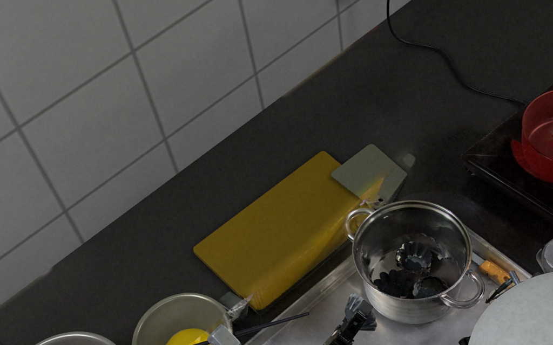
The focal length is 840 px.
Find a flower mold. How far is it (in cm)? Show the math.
Pixel: (415, 261)
Opposite edges: (397, 254), (430, 258)
Size in the image = √((430 - 397)² + (258 - 254)²) = 33 px
Real size ≈ 6.0 cm
Depth = focal length × real size / size in the image = 840 × 6.0 / 33 = 152.7 cm
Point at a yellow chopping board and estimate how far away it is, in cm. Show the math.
Pixel: (252, 250)
Opposite edges: (224, 282), (348, 189)
Size in the image = √((348 - 224)² + (282 - 189)²) = 155 px
Real size ≈ 30.5 cm
Depth = focal length × real size / size in the image = 840 × 30.5 / 155 = 165.3 cm
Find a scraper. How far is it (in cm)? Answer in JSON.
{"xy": [373, 166], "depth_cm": 168.8}
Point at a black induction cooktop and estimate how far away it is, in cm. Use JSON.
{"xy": [529, 188], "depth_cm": 154.0}
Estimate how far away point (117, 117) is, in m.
1.553
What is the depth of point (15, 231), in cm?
153.4
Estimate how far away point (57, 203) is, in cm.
156.8
